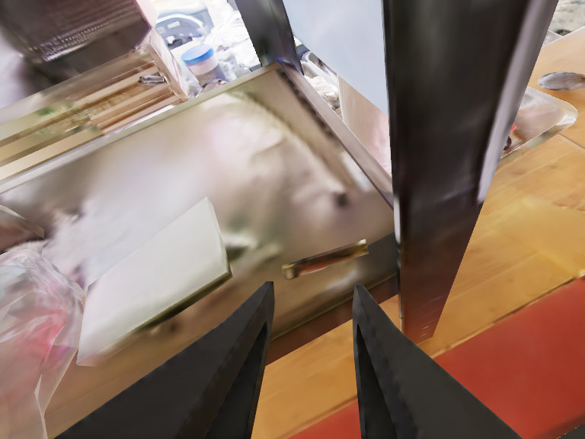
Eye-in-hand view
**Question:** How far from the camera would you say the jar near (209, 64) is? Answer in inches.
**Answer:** 41 inches

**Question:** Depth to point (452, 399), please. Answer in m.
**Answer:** 0.05 meters

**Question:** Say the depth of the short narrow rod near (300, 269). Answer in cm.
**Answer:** 15 centimeters

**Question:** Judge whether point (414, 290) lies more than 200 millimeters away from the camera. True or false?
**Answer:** False

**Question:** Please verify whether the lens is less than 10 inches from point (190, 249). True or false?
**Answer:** True

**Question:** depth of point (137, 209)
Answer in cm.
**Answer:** 25 centimeters

